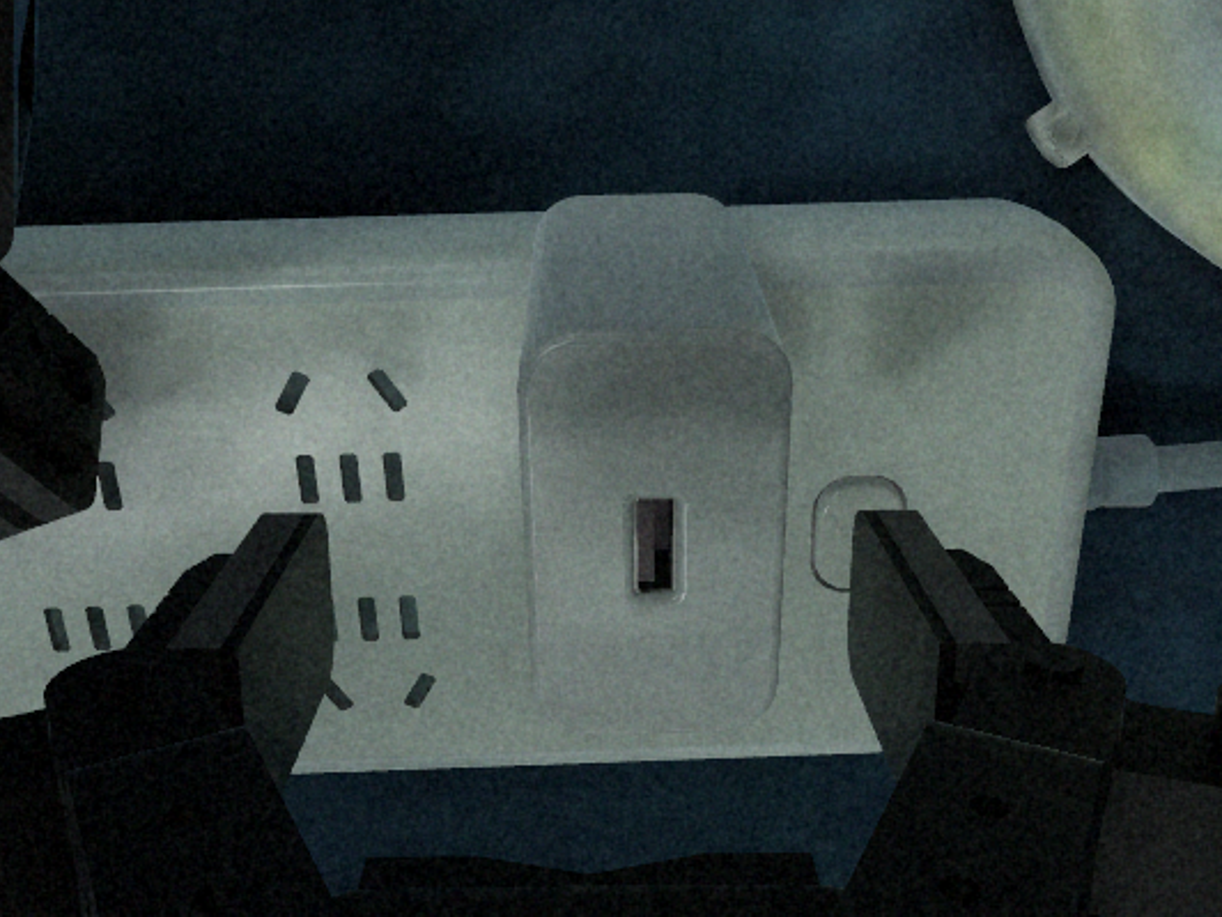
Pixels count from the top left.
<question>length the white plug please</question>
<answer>It measures roughly 7 cm.</answer>
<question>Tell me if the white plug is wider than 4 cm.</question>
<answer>no</answer>
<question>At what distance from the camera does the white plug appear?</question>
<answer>Close to 13 cm.</answer>
